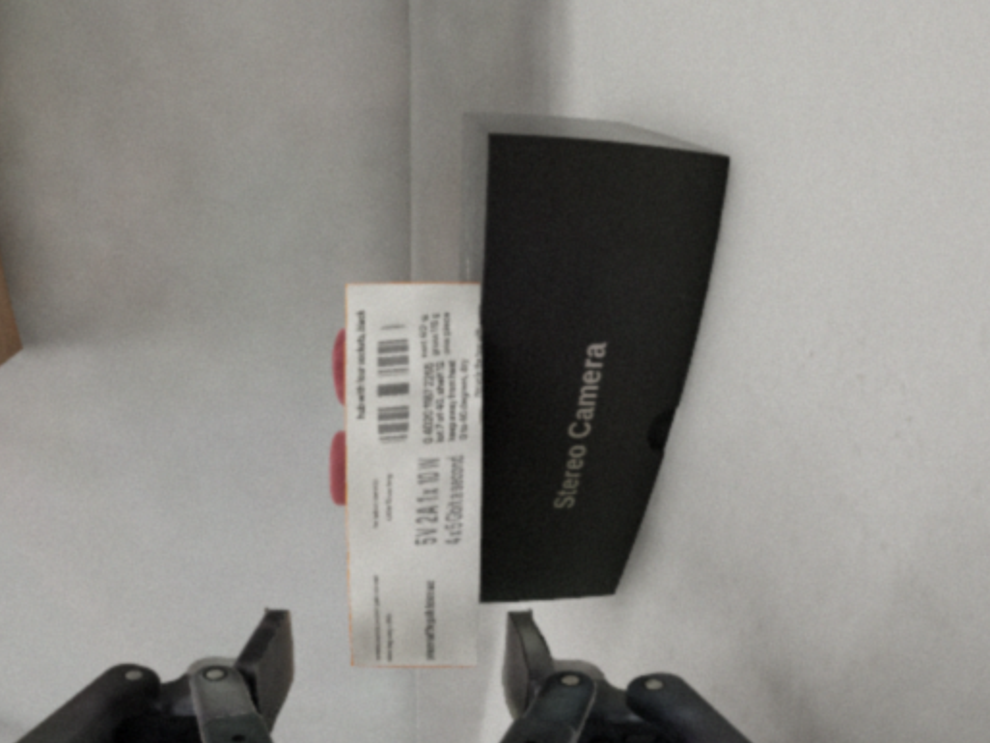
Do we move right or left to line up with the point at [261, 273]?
left
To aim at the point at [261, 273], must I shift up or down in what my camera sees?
up
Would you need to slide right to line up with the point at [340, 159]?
no
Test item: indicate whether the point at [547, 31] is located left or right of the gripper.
right
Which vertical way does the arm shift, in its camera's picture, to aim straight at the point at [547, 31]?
up
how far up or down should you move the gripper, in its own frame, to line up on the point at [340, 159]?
237 mm up
